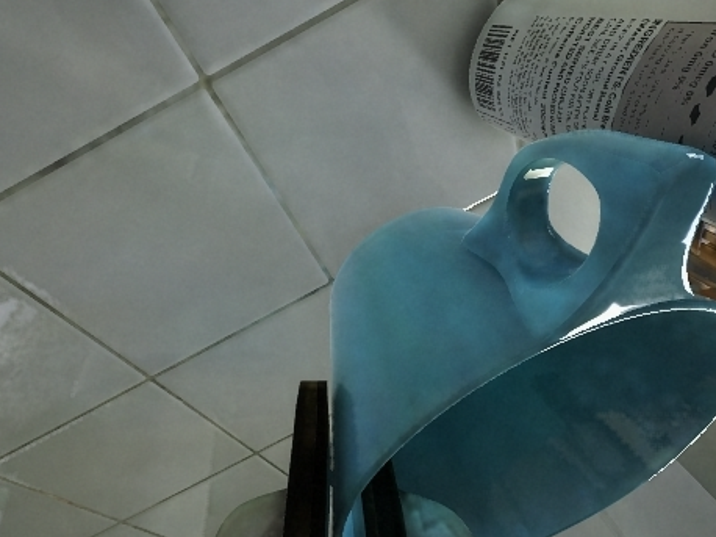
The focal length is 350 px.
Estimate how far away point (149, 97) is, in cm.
12.3
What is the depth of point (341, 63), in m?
0.132
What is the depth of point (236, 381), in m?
0.208
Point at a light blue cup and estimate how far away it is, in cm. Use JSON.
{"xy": [551, 384], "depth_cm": 11.9}
